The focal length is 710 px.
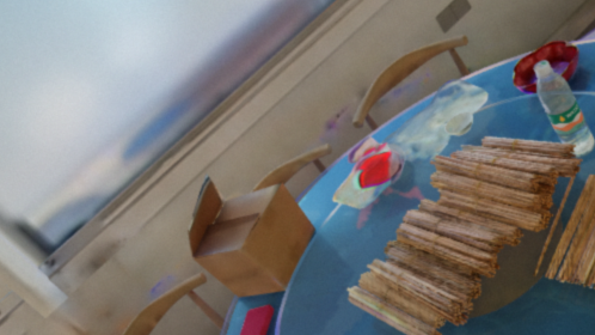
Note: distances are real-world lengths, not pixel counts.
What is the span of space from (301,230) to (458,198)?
51.8 centimetres

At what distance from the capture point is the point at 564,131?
1.459m

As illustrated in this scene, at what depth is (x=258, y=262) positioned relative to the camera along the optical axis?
1773mm

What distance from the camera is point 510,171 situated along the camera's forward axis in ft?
4.760

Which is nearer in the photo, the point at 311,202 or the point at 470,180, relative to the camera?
the point at 470,180

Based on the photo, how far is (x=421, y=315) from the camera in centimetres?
140.0

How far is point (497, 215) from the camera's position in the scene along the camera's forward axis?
1.427 meters

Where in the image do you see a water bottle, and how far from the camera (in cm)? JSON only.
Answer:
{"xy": [552, 98], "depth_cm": 141.6}

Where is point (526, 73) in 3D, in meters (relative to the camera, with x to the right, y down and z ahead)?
(0.609, -0.250, 1.874)

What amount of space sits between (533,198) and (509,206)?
0.053 metres

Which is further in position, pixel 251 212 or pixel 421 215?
pixel 251 212

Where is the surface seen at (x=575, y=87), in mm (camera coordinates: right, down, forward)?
(685, -196, 1733)

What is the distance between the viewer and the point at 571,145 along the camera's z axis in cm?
144.6

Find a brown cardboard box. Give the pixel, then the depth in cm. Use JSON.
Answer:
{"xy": [261, 259], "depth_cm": 177.9}

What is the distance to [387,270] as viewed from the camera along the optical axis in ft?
4.910

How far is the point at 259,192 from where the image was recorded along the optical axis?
1891 mm

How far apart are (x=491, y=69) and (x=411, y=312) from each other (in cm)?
88.8

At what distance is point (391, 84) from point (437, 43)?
0.700 feet
